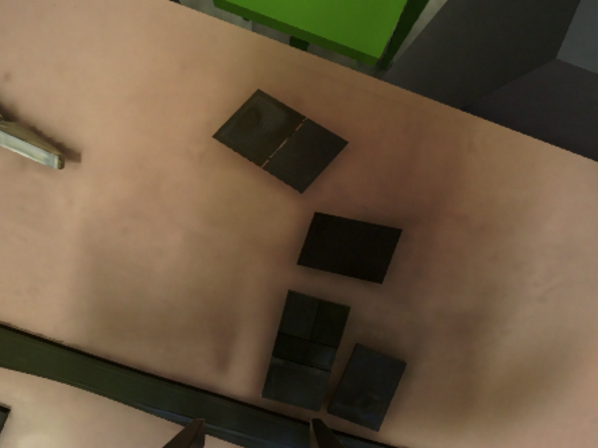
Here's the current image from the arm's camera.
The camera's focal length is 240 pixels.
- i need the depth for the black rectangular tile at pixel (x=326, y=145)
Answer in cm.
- About 10.0cm
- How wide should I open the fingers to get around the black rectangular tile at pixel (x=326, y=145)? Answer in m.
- About 0.020m
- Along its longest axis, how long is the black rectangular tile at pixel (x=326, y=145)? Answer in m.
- About 0.029m
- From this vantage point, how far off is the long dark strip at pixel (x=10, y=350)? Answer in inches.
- About 4.3in
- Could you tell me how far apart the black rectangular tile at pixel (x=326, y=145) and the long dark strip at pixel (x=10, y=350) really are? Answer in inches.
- About 6.7in
